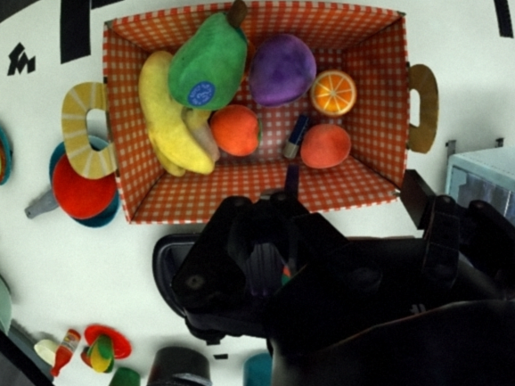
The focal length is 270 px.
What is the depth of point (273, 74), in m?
0.220
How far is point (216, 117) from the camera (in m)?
0.244
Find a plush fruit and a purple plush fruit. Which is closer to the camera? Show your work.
Plush fruit: pixel (320, 149), depth ≈ 25.0 cm
Purple plush fruit: pixel (273, 67), depth ≈ 21.8 cm
Depths: 21.8 < 25.0
Closer to the camera: purple plush fruit
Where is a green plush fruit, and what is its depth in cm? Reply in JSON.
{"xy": [219, 36], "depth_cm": 16.4}
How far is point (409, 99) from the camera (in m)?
0.227
